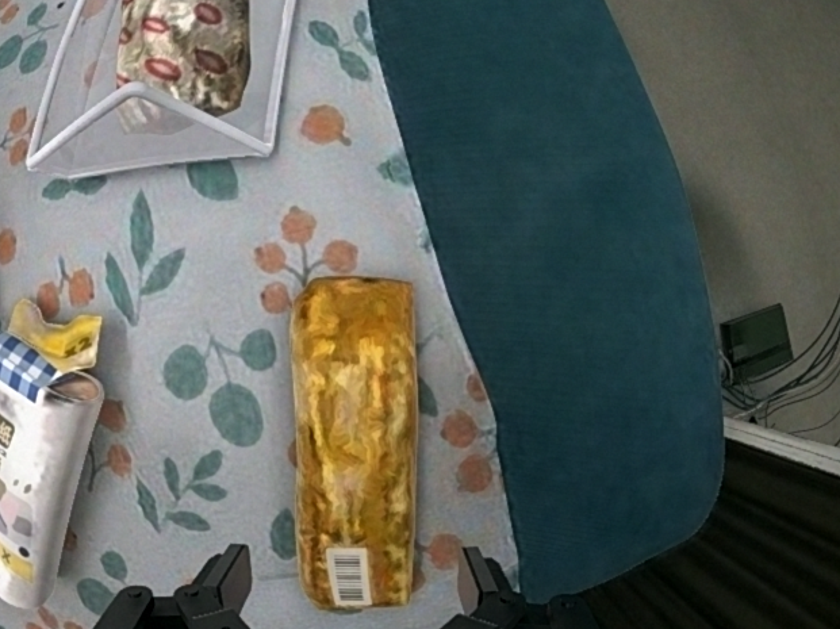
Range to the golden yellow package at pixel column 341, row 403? Roughly 23 cm.
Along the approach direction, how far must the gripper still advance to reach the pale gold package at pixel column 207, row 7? Roughly 5 cm.
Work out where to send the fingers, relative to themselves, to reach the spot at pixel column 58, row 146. Left: 16 cm, up: 19 cm, forward: 2 cm.
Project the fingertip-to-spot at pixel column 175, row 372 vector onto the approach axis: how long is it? Roughly 8 cm.
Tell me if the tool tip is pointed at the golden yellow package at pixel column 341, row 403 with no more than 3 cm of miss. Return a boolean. False
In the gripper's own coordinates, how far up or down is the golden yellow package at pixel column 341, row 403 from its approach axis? Up: 6 cm.
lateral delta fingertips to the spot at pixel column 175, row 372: Left: 11 cm.
